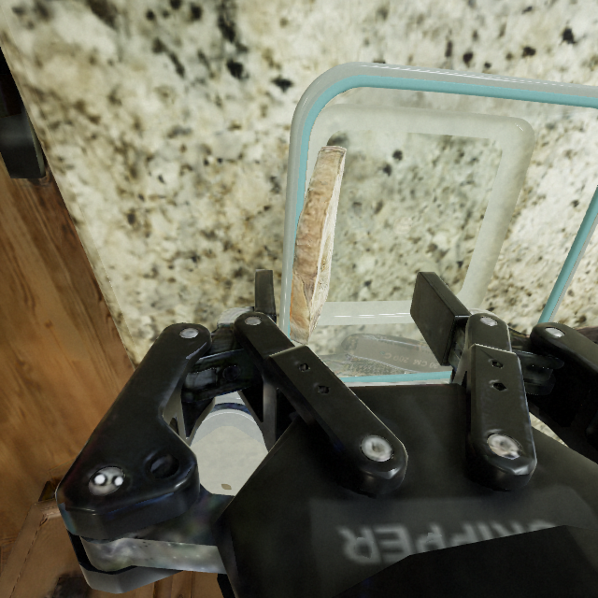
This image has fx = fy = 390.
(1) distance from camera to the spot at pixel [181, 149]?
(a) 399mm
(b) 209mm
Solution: b
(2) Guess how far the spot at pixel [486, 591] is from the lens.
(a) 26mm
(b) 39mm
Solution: b
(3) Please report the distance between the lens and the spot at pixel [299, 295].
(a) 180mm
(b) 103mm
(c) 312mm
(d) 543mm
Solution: a
